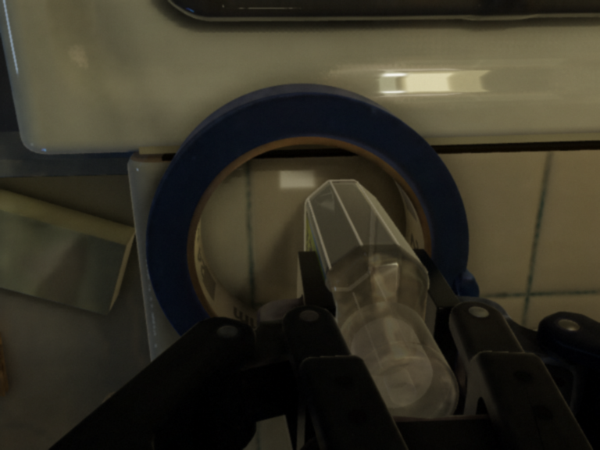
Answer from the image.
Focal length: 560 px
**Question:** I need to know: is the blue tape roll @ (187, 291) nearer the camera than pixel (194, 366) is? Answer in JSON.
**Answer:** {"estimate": false}

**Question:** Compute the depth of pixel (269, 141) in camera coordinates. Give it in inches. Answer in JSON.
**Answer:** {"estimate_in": 6.8}

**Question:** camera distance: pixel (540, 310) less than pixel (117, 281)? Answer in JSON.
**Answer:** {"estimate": true}

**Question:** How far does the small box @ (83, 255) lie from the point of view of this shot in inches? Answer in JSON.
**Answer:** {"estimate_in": 14.5}

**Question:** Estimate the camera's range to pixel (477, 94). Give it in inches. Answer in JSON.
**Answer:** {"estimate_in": 7.9}

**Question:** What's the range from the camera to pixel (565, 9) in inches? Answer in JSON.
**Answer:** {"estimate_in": 7.4}

